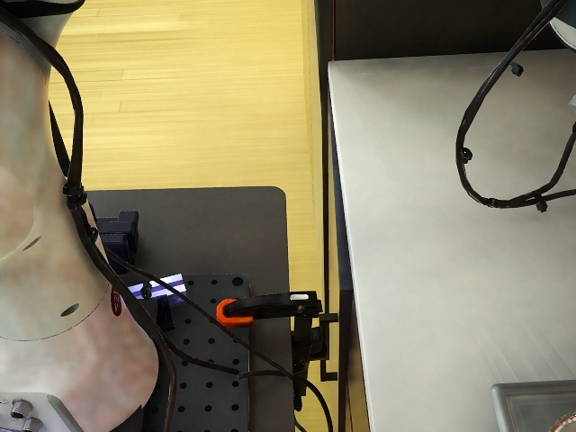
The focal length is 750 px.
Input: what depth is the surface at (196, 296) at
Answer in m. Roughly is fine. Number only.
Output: 0.81
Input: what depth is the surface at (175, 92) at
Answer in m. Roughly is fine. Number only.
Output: 2.45
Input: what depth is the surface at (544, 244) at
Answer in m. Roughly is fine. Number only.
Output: 0.81
